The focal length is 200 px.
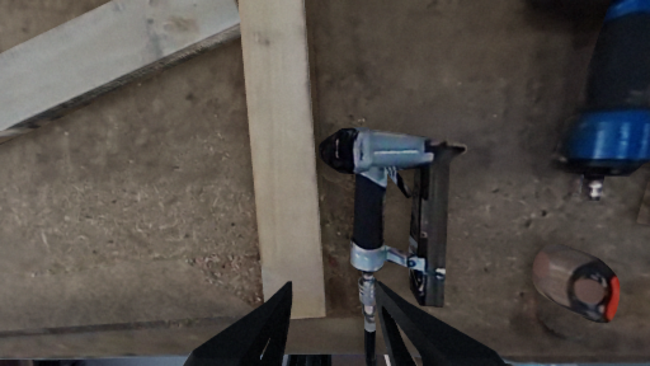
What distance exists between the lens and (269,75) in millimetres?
235

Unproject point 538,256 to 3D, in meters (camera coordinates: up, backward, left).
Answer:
(-0.097, -0.264, -0.284)

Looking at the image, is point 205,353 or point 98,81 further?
point 98,81

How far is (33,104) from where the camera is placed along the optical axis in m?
0.242

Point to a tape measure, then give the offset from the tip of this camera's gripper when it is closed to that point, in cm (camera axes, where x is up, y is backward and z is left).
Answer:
[599,287], offset (-5.0, -9.7, -31.8)

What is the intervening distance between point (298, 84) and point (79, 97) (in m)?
0.268

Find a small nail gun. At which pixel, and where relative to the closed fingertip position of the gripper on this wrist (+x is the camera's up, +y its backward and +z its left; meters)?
(362, 153), offset (0.105, -0.069, -0.033)

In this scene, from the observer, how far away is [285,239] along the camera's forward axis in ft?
0.830

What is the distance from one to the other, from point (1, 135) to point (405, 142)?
49.6 cm

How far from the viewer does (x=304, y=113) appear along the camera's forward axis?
23.8 cm

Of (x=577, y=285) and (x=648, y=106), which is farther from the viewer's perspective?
(x=577, y=285)

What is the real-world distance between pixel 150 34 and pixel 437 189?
1.237 ft

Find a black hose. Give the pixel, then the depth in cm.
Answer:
[371, 357], 26.0 cm

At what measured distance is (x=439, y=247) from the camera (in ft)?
0.766

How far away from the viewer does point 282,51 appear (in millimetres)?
232

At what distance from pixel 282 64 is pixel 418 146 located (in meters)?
0.181

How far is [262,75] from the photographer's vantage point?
235 millimetres

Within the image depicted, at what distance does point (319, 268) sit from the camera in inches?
10.08

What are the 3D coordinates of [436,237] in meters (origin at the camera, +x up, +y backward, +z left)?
(-0.063, -0.232, -0.130)
